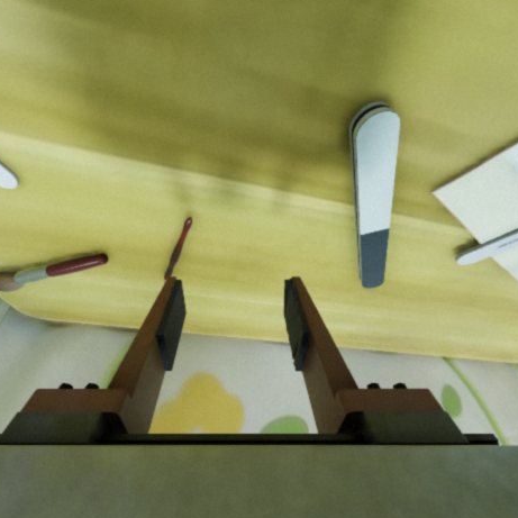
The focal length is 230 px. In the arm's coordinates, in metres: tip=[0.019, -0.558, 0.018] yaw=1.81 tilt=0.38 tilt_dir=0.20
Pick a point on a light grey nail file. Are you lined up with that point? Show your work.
Light grey nail file: at (467, 257)
Where the gripper would land: (236, 213)
Gap right in the image ≈ 0.195 m
Gap up in the image ≈ -0.037 m
Image right, in the arm's axes = (cos(yaw), sin(yaw)) = (cos(1.81), sin(1.81)) = (-0.237, 0.972)
Image up, in the arm's axes = (-sin(yaw), cos(yaw)) = (-0.972, -0.237)
Move = gap right * image right + gap up * image up = 0.195 * (-0.237, 0.972) + (-0.037) * (-0.972, -0.237) = (-0.010, 0.198) m
Target = tip + move = (0.019, -0.558) + (-0.010, 0.198) = (0.009, -0.360) m
Length of the move = sqrt((-0.010)^2 + 0.198^2) = 0.198 m
Lined up (within 0.02 m)? 0.198 >= 0.02, so no
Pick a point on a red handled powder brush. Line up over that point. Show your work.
Red handled powder brush: at (9, 283)
Where the gripper would land: (236, 213)
Gap right in the image ≈ -0.226 m
Gap up in the image ≈ -0.085 m
Image right, in the arm's axes = (cos(yaw), sin(yaw)) = (cos(1.81), sin(1.81)) = (-0.237, 0.972)
Image up, in the arm's axes = (-sin(yaw), cos(yaw)) = (-0.972, -0.237)
Move = gap right * image right + gap up * image up = -0.226 * (-0.237, 0.972) + (-0.085) * (-0.972, -0.237) = (0.136, -0.200) m
Target = tip + move = (0.019, -0.558) + (0.136, -0.200) = (0.155, -0.758) m
Length of the move = sqrt(0.136^2 + (-0.200)^2) = 0.242 m
Lined up before the move (within 0.02 m)? 0.242 >= 0.02, so no
